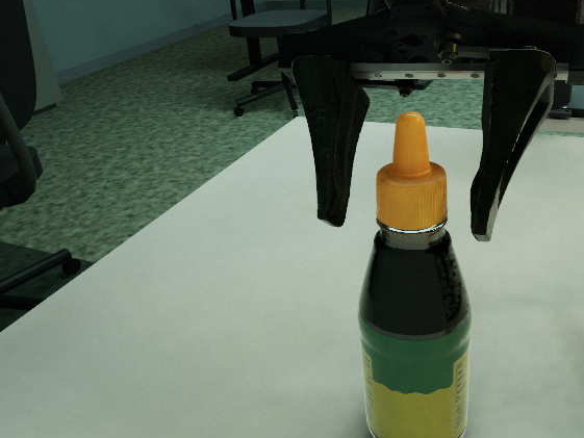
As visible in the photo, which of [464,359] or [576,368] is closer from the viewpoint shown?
[464,359]

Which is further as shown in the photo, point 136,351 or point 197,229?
point 197,229

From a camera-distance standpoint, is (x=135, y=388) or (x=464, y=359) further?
(x=135, y=388)

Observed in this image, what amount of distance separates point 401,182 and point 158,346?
9.59 inches

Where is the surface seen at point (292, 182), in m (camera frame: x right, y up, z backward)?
(0.000, 0.039, -0.626)

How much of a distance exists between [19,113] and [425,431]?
4.949ft

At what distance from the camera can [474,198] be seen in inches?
9.17

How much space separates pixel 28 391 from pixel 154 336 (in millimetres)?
85

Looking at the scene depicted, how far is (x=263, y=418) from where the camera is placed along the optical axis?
1.117ft

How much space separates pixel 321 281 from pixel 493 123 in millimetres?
249

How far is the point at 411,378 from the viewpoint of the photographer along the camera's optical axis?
0.268 m

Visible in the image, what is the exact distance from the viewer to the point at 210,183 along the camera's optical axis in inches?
25.51

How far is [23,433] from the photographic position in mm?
356

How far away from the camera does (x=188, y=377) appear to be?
1.247 ft

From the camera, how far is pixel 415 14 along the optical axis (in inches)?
9.40

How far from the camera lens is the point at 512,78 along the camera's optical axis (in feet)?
0.740

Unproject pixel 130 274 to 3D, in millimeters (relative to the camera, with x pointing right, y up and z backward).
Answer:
(-135, -47, -501)

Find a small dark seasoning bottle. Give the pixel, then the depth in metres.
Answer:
[401, 414], 0.282 metres
